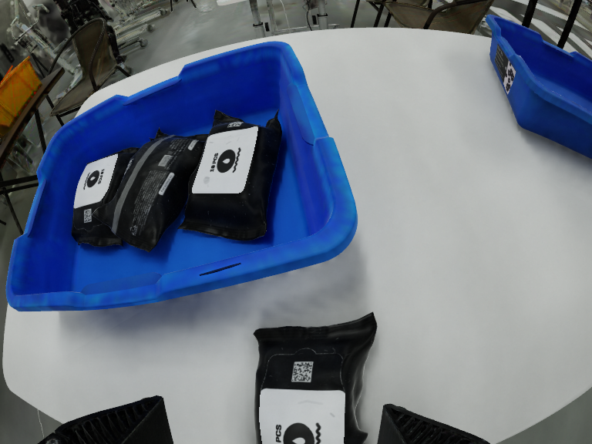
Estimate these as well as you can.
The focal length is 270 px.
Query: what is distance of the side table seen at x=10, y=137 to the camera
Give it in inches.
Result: ~21.4 in.
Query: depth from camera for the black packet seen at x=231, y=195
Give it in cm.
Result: ~21.9 cm.
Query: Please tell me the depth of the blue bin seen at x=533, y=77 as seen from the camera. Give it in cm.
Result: ~18.8 cm.
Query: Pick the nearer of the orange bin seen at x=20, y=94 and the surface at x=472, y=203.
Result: The surface at x=472, y=203.
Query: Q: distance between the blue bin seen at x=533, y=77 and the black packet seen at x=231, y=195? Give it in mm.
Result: ~339 mm.
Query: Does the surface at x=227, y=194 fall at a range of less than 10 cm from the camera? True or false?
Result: False.
